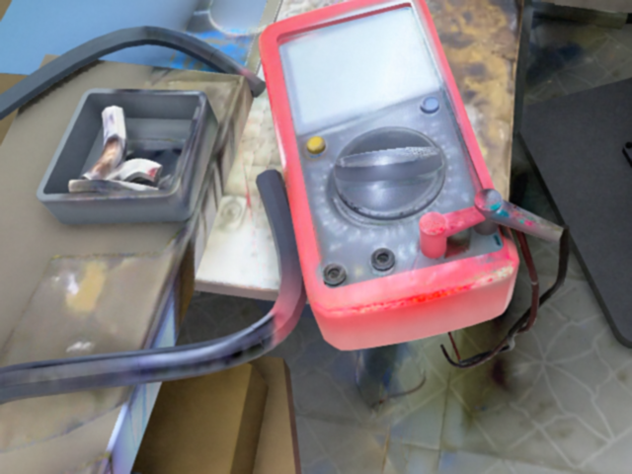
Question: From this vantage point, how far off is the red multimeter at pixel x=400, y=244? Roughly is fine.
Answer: about 26 centimetres

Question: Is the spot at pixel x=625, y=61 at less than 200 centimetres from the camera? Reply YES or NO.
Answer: YES

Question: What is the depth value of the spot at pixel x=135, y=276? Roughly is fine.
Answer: about 30 centimetres

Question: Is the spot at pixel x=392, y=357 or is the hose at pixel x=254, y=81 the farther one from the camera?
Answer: the spot at pixel x=392, y=357

